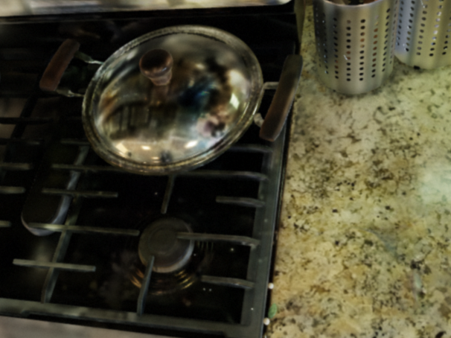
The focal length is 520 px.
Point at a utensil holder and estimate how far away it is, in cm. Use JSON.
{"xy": [328, 19], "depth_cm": 71.2}
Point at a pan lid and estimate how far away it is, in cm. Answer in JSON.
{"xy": [152, 94], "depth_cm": 72.8}
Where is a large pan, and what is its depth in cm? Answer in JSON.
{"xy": [275, 110], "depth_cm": 67.4}
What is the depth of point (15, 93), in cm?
92.9
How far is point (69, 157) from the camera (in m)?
0.86
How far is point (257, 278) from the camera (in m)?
0.67
